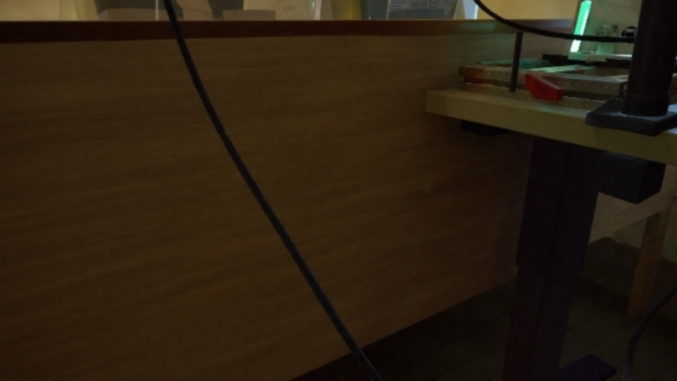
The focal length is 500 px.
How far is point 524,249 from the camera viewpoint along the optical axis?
3.138ft

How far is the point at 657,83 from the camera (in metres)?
0.484

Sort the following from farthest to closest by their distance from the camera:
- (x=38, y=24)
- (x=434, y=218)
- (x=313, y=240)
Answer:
(x=434, y=218) → (x=313, y=240) → (x=38, y=24)

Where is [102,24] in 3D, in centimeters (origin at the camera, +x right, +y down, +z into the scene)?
(-22.4, -15.7, 47.6)

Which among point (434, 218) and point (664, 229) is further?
point (664, 229)

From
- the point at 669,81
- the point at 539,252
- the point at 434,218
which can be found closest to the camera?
the point at 669,81

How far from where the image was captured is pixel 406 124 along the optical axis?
2.440 feet

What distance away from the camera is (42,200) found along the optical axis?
1.583 ft

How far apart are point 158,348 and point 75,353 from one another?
0.091 meters

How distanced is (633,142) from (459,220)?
392 millimetres

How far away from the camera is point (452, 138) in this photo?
81.2cm

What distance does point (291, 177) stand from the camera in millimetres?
644

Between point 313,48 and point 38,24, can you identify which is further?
point 313,48

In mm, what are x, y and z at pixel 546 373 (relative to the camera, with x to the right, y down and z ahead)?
(431, 379, 1049)

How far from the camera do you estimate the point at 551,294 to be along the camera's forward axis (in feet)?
3.180

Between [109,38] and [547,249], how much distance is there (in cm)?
78.7

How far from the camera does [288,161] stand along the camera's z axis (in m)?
0.634

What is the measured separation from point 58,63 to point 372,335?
0.595m

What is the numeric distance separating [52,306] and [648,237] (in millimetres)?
1508

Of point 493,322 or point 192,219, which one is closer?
point 192,219

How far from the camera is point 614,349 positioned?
1.382 meters

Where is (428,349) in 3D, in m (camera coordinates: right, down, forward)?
(0.245, 0.433, 1.376)

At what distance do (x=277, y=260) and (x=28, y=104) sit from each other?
33.8 centimetres
